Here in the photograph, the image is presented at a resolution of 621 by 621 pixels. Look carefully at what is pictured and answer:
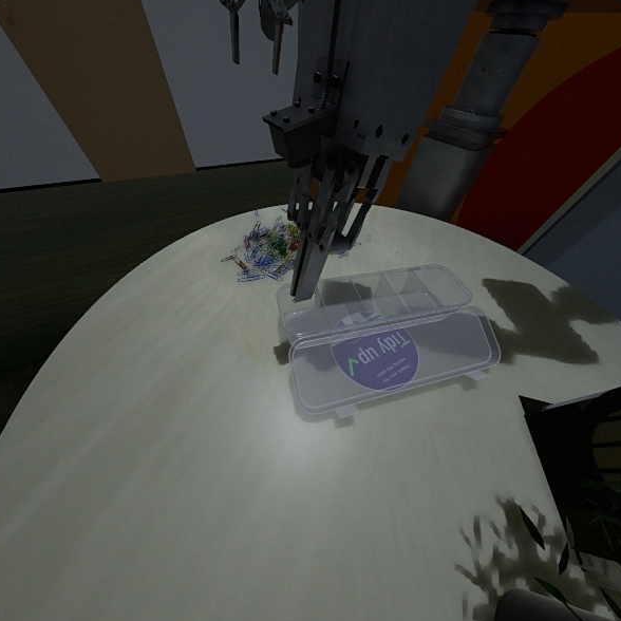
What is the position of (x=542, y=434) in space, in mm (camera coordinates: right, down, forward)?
(263, 142, 229)

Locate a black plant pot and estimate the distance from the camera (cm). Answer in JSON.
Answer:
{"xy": [530, 618], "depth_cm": 13.7}

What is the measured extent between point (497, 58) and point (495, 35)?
3.4 centimetres

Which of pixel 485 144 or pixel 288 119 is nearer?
pixel 288 119

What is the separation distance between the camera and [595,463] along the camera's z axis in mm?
182

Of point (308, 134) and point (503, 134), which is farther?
point (503, 134)

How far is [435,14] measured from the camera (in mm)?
88

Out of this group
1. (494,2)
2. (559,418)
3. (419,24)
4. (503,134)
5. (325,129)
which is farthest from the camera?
(503,134)

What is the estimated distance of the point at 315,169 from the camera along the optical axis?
15.9cm

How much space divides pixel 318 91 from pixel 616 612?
333 millimetres

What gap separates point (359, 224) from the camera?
0.543 feet

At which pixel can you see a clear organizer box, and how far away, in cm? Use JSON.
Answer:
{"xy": [337, 345], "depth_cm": 25.7}

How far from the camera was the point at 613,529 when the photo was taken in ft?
0.408

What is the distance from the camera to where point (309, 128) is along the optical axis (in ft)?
0.388

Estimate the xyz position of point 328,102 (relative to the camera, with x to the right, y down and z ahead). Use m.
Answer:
(0.011, -0.117, 0.120)

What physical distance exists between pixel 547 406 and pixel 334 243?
33.7cm

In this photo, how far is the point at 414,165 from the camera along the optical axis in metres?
0.572

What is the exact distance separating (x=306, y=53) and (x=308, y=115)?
0.164 feet

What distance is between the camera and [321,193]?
0.152m
